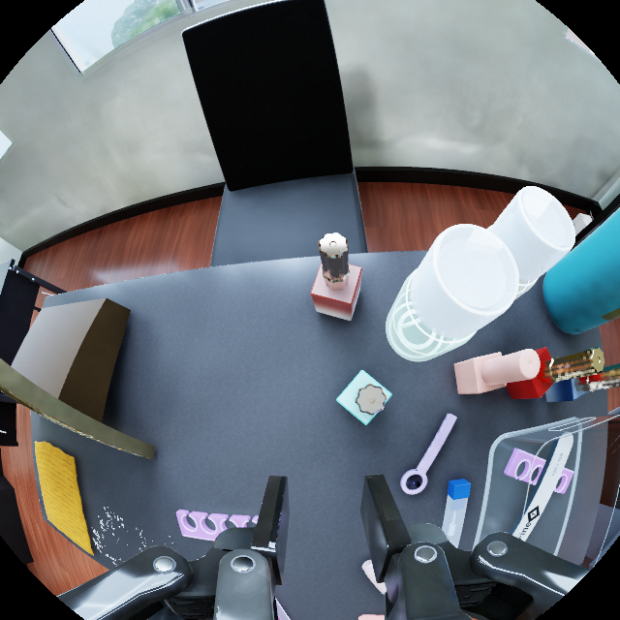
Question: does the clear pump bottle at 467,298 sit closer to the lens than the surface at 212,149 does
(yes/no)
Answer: Yes.

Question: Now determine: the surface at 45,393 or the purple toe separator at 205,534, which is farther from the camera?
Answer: purple toe separator at 205,534

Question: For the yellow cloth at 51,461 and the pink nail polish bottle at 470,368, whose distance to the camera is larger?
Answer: yellow cloth

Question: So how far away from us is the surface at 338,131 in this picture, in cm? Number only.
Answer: 52.3

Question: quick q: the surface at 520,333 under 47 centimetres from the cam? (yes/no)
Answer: Yes.

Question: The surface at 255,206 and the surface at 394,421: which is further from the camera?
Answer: surface at 255,206

